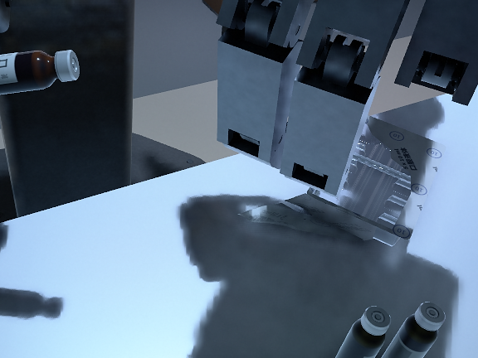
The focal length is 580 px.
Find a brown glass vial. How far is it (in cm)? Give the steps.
Location: (40, 71)
Endpoints: (18, 52), (23, 91)
Span in the image = √((23 - 18)² + (91 - 52)²) = 39 px
Actual span ≈ 1.8 cm
Depth = focal length · actual span / span in the image = 580 · 1.8 / 39 = 26.8 cm
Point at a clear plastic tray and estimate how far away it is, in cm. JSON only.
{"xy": [363, 191], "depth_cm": 45.2}
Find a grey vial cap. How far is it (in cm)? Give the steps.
Location: (67, 59)
Endpoints: (64, 50), (69, 81)
Span in the image = √((69 - 64)² + (81 - 50)²) = 31 px
Actual span ≈ 1.4 cm
Depth = focal length · actual span / span in the image = 580 · 1.4 / 31 = 26.2 cm
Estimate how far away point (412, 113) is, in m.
0.536
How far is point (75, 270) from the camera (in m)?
0.374
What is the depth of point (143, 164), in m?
1.046
